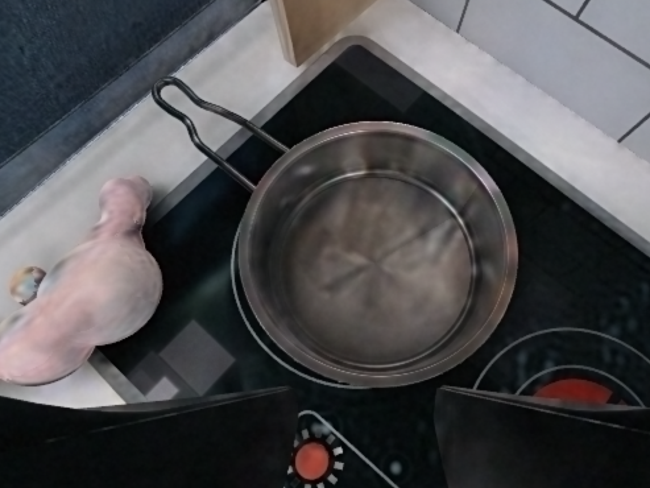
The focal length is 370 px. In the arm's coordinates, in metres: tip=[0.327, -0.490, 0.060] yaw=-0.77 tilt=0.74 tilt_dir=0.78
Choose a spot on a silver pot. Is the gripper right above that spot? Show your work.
Silver pot: pixel (371, 301)
Going straight down, the gripper lands at: (363, 391)
Error right in the image ≈ 0.002 m
Error up in the image ≈ 0.035 m
Image right, in the arm's axes = (cos(yaw), sin(yaw)) = (cos(-0.77), sin(-0.77)) = (0.718, -0.696)
Image up, in the arm's axes = (-sin(yaw), cos(yaw)) = (0.696, 0.718)
Move = error right × image right + error up × image up = 0.002 × (0.718, -0.696) + 0.035 × (0.696, 0.718) = (0.026, 0.024) m
Goal = tip + move = (0.327, -0.490) + (0.026, 0.024) = (0.353, -0.466) m
Distance to move = √(0.026² + 0.024²) = 0.035 m
Lined up (within 0.02 m)? 0.035 ≥ 0.02, so no
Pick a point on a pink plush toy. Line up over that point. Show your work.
Pink plush toy: pixel (78, 301)
Going straight down, the gripper lands at: (363, 391)
Error right in the image ≈ -0.094 m
Error up in the image ≈ 0.030 m
Image right, in the arm's axes = (cos(yaw), sin(yaw)) = (cos(-0.77), sin(-0.77)) = (0.718, -0.696)
Image up, in the arm's axes = (-sin(yaw), cos(yaw)) = (0.696, 0.718)
Move = error right × image right + error up × image up = -0.094 × (0.718, -0.696) + 0.030 × (0.696, 0.718) = (-0.047, 0.087) m
Goal = tip + move = (0.327, -0.490) + (-0.047, 0.087) = (0.280, -0.403) m
Distance to move = √((-0.047)² + 0.087²) = 0.099 m
Lined up already (within 0.02 m)? 0.099 ≥ 0.02, so no
